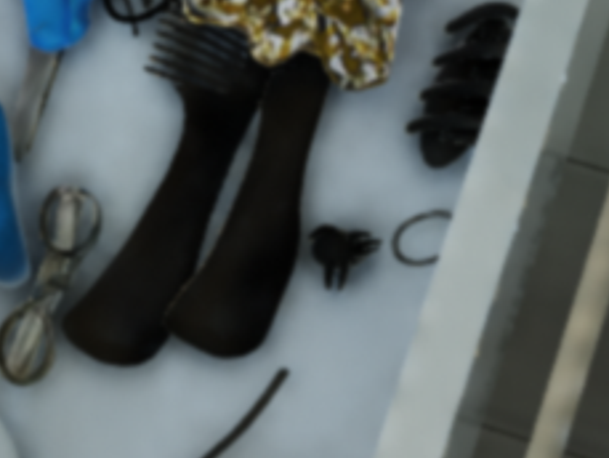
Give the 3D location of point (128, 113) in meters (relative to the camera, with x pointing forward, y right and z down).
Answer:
(0.790, -0.069, -0.045)

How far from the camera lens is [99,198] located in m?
0.782

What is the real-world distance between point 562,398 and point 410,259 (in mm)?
175

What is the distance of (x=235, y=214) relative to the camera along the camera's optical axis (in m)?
0.767

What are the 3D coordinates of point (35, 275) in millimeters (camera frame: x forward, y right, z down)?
(775, -103, 18)

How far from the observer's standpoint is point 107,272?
0.766 meters

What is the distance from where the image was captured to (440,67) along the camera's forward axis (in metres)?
0.787

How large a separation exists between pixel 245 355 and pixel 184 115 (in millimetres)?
96

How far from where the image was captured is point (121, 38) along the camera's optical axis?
799mm

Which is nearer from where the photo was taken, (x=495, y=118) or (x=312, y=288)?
(x=495, y=118)

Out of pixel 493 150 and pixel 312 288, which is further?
pixel 312 288

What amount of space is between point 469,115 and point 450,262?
0.601ft

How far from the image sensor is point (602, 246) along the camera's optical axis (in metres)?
0.610

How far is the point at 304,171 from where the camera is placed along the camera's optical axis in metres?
0.774

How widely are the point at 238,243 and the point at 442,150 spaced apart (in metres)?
0.085

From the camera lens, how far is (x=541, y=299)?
54.78 inches

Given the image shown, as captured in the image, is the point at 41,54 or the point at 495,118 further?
the point at 41,54

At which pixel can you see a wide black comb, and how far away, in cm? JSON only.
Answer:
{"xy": [128, 283], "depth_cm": 76.6}
